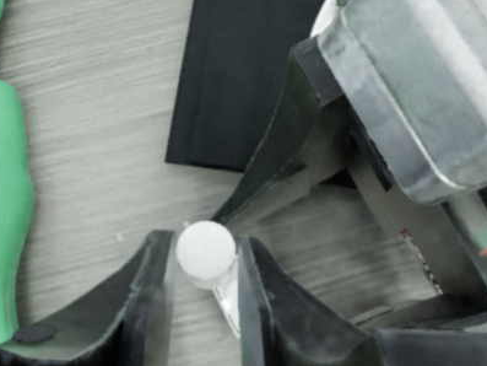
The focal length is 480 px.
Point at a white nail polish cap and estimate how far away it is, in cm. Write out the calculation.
Pixel: (214, 256)
Opposite edges: (176, 254), (235, 254)
Apparent size = 235 − 176 = 59 px
Real size ≈ 1.5 cm
Distance from the camera = focal length × real size / apparent size = 480 × 1.5 / 59 = 12.2 cm
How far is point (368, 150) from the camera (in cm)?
18.3
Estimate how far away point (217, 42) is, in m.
0.265
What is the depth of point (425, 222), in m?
0.147
